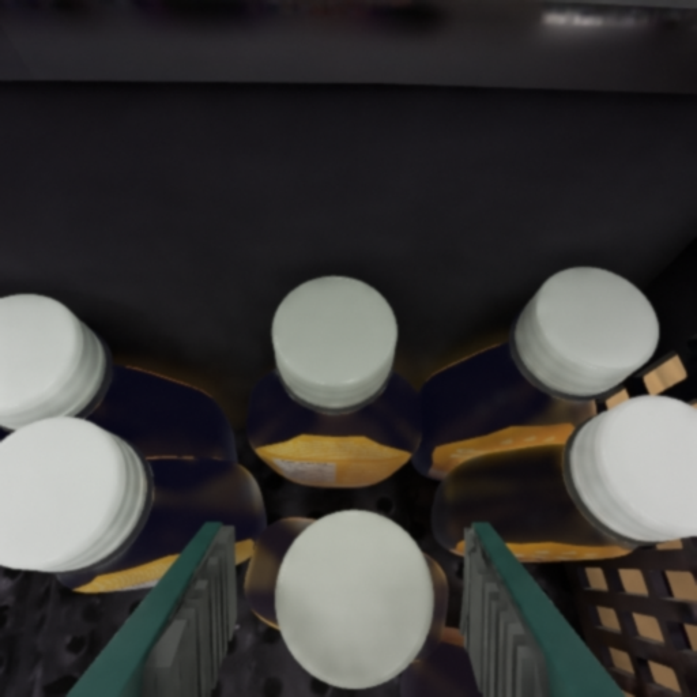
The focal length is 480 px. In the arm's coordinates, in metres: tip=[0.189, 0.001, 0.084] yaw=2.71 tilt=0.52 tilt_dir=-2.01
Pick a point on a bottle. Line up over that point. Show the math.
Bottle: at (346, 346)
Going straight down, the gripper lands at: (346, 572)
Offset right in the image ≈ -0.001 m
Offset up in the image ≈ 0.058 m
Image right, in the arm's axes = (cos(yaw), sin(yaw)) = (cos(2.71), sin(2.71)) = (-0.908, 0.418)
Image up, in the arm's axes = (-sin(yaw), cos(yaw)) = (-0.418, -0.908)
Move = offset right × image right + offset up × image up = -0.001 × (-0.908, 0.418) + 0.058 × (-0.418, -0.908) = (-0.023, -0.053) m
New position = tip + move = (0.189, 0.001) + (-0.023, -0.053) = (0.166, -0.052) m
Distance to move = √((-0.023)² + (-0.053)²) = 0.058 m
Lined up to begin with (within 0.02 m)? 0.058 ≥ 0.02, so no
